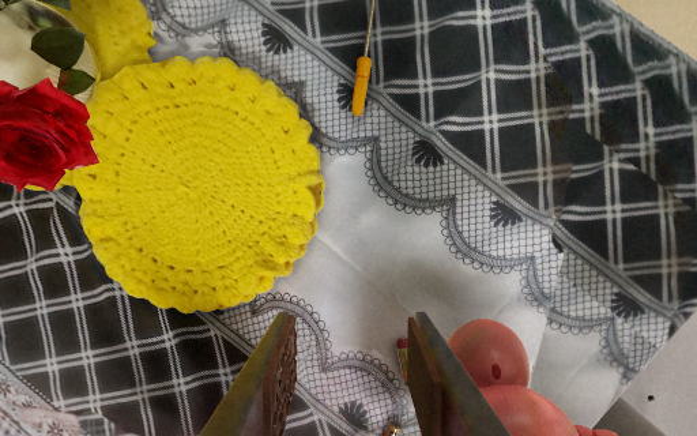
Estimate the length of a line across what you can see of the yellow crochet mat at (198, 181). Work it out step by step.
True size ≈ 27.9 cm
Edge pixels: (174, 55), (223, 309)
Apparent size = √((223 - 174)² + (309 - 55)²) = 259 px
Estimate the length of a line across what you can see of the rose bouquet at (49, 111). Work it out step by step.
True size ≈ 13.1 cm
Edge pixels: (49, 27), (49, 192)
Apparent size = 192 - 27 = 165 px
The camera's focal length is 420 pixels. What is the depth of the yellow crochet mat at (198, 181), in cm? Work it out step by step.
Distance from the camera = focal length × true size / apparent size = 420 × 27.9 / 259 = 45.2 cm
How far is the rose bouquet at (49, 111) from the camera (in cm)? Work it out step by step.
Distance from the camera = focal length × true size / apparent size = 420 × 13.1 / 165 = 33.3 cm
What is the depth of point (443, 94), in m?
0.446
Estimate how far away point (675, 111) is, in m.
0.425
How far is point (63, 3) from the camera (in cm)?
35.7
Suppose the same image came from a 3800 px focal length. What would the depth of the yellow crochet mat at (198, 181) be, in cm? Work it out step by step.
Distance from the camera = focal length × true size / apparent size = 3800 × 27.9 / 259 = 409.3 cm
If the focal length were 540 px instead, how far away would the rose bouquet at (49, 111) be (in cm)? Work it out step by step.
Distance from the camera = focal length × true size / apparent size = 540 × 13.1 / 165 = 42.9 cm
